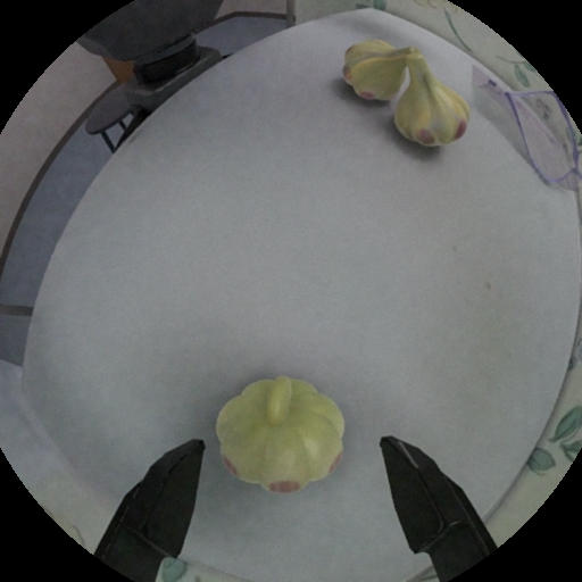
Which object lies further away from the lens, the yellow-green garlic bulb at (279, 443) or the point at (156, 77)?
That would be the point at (156, 77).
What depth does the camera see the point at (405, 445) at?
Somewhere near 2.6 inches.
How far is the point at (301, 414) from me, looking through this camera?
Roughly 3.2 inches.
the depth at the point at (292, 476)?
It's 2.5 inches away.
